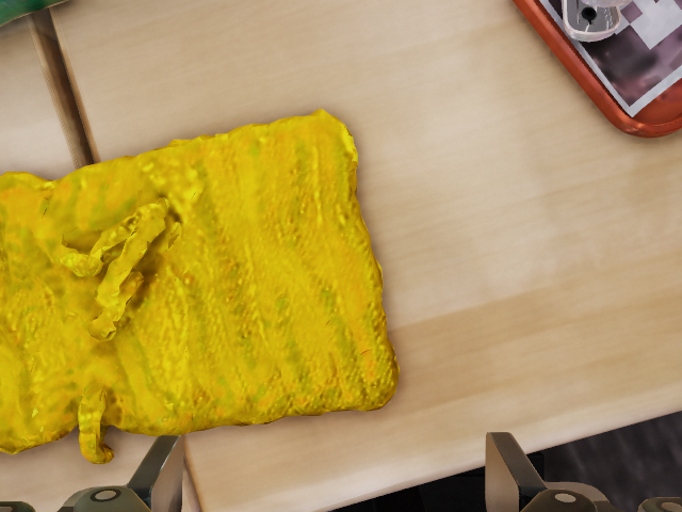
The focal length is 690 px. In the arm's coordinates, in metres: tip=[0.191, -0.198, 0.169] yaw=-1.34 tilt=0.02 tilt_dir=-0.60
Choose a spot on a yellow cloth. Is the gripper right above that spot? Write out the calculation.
Yellow cloth: pixel (137, 281)
Spot straight below the gripper: (333, 326)
Offset right in the picture ≈ -0.108 m
Offset up in the picture ≈ 0.029 m
Picture right, in the arm's axes = (cos(yaw), sin(yaw)) = (cos(-1.34), sin(-1.34)) = (0.229, -0.973)
Picture up, in the arm's axes = (-sin(yaw), cos(yaw)) = (0.973, 0.229)
Move = offset right × picture right + offset up × picture up = -0.108 × (0.229, -0.973) + 0.029 × (0.973, 0.229) = (0.003, 0.112) m
Target = tip + move = (0.191, -0.198) + (0.003, 0.112) = (0.194, -0.086) m
Length of the move = √(0.003² + 0.112²) = 0.112 m
Lined up (within 0.02 m)? 0.112 ≥ 0.02, so no
